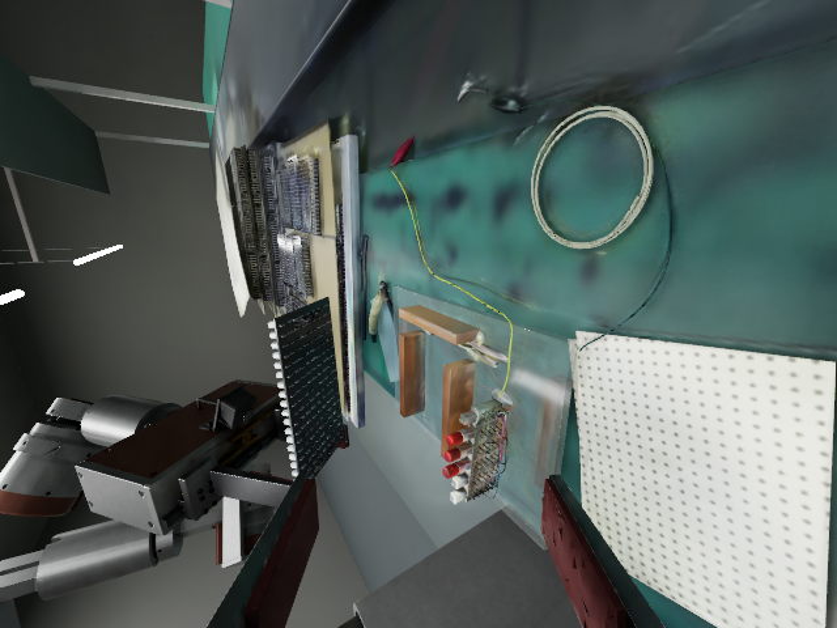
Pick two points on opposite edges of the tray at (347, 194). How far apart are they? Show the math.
Physical size ≈ 52.6 cm
Edges: (344, 136), (353, 423)
Size in pixels = sqrt((353 - 344)^2 + (423 - 136)^2) = 287 px
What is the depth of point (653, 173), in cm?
19.3
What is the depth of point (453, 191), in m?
0.35
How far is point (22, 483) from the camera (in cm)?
31.1
